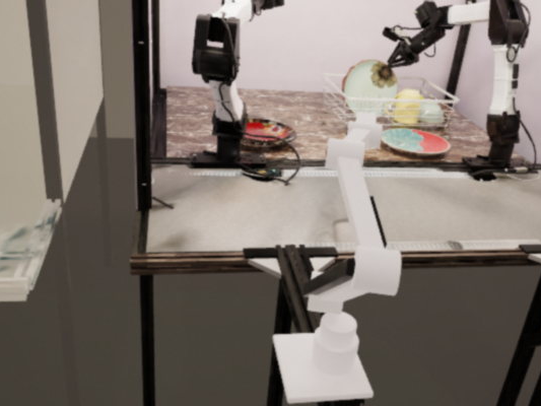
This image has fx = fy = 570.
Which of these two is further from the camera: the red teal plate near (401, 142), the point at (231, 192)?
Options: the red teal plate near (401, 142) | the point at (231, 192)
the red teal plate near (401, 142)

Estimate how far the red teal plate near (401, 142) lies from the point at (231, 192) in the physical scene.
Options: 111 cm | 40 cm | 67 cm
67 cm

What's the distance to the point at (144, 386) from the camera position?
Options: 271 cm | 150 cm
150 cm

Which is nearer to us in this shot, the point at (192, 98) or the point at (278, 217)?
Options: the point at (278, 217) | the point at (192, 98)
the point at (278, 217)

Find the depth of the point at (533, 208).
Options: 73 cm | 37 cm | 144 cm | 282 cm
144 cm

